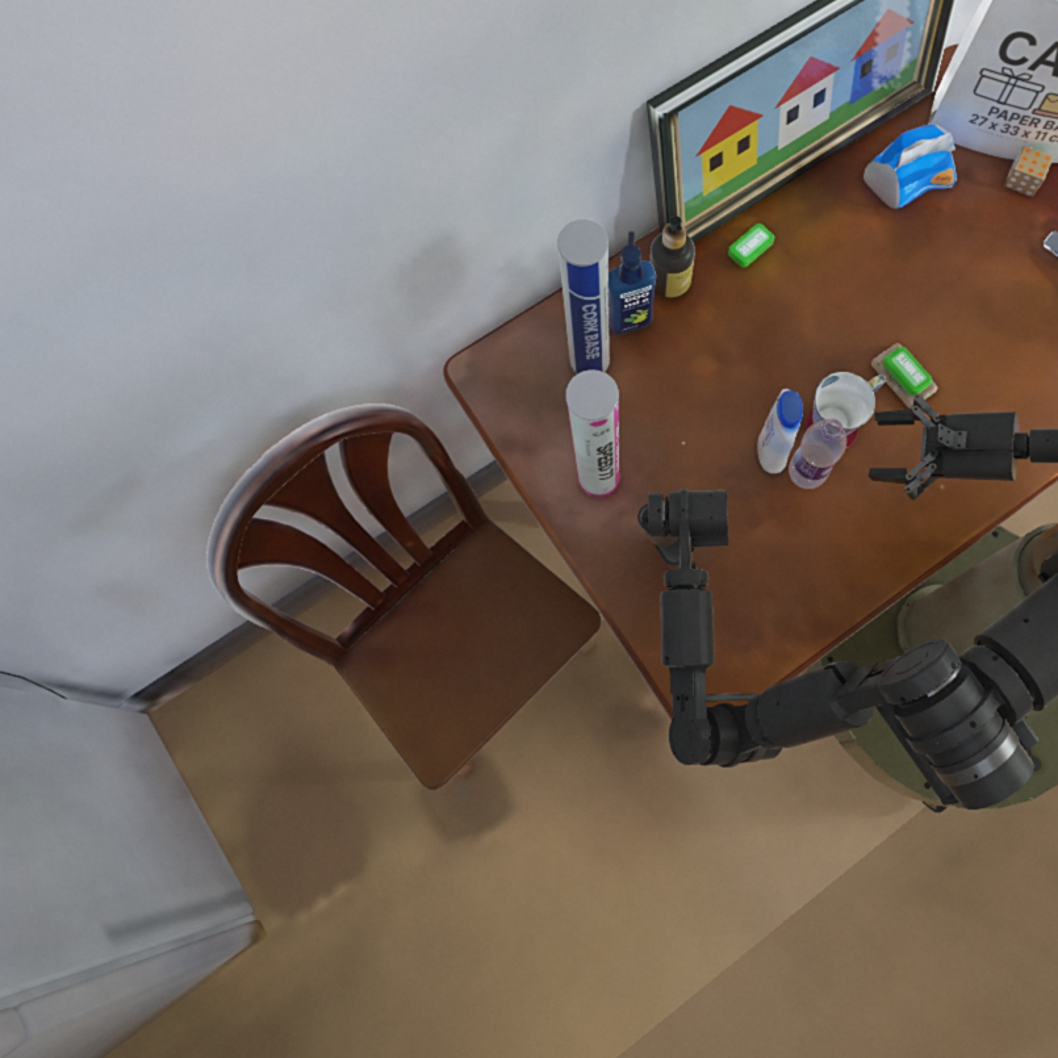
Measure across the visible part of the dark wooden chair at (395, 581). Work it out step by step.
Physical span ≈ 41.9 cm
Opposite edges: (319, 659), (478, 498)
Apparent span = √((478 − 319)² + (659 − 498)²) = 226 px
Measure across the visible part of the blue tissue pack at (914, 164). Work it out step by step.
Physical span ≈ 15.1 cm
Opposite edges: (866, 183), (949, 151)
Apparent span = √((949 − 866)² + (183 − 151)²) = 89 px
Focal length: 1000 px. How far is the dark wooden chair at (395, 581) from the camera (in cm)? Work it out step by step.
Depth = focal length × physical span ÷ apparent span = 1000 × 41.9 ÷ 226 = 185.4 cm
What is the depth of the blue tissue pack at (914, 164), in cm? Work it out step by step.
Depth = focal length × physical span ÷ apparent span = 1000 × 15.1 ÷ 89 = 169.7 cm
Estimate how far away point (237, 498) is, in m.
1.44
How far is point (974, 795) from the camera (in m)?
0.98
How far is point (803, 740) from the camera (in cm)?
113.2
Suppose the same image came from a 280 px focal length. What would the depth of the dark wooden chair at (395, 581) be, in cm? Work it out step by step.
Depth = focal length × physical span ÷ apparent span = 280 × 41.9 ÷ 226 = 51.9 cm
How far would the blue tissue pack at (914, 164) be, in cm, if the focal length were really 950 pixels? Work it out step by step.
Depth = focal length × physical span ÷ apparent span = 950 × 15.1 ÷ 89 = 161.2 cm
